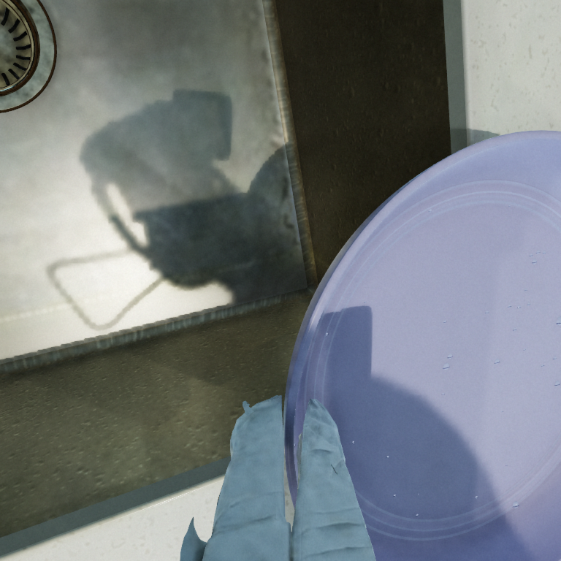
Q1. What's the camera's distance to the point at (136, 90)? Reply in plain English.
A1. The camera is separated from the point at (136, 90) by 0.314 m.

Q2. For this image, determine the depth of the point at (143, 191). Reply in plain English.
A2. The point at (143, 191) appears at a camera distance of 0.330 m.

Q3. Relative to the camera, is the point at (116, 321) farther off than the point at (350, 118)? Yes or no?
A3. Yes.

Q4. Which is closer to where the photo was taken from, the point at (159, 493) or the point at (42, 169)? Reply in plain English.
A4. Between the point at (159, 493) and the point at (42, 169), the lens is nearest to the point at (159, 493).

